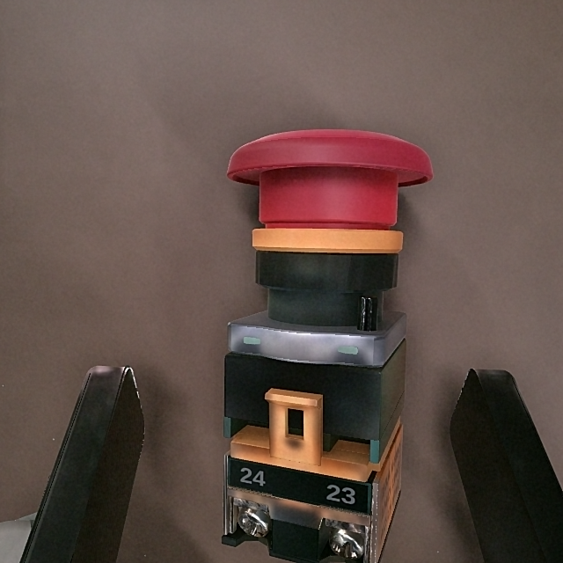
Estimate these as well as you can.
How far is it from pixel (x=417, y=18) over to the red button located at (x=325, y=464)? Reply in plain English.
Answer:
10 centimetres or so.
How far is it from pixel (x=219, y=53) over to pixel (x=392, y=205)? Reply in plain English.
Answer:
6 centimetres or so.
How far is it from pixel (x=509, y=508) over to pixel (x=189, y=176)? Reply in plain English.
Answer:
9 centimetres or so.
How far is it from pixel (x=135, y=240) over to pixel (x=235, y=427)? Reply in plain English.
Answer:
5 centimetres or so.
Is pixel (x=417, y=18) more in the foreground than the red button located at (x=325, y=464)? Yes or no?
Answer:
No.
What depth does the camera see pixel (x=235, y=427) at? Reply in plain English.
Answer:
Roughly 9 centimetres.
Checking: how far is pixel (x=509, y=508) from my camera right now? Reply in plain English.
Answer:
Somewhere near 8 centimetres.
